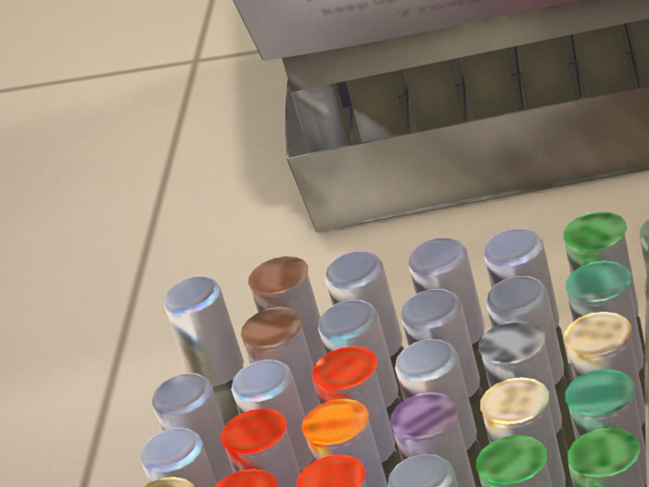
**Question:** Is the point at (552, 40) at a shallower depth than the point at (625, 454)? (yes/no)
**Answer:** No

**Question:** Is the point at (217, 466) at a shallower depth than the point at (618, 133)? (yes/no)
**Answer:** Yes

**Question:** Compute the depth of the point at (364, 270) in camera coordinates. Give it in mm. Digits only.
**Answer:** 559

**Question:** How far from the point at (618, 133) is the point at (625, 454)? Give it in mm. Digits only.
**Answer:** 233

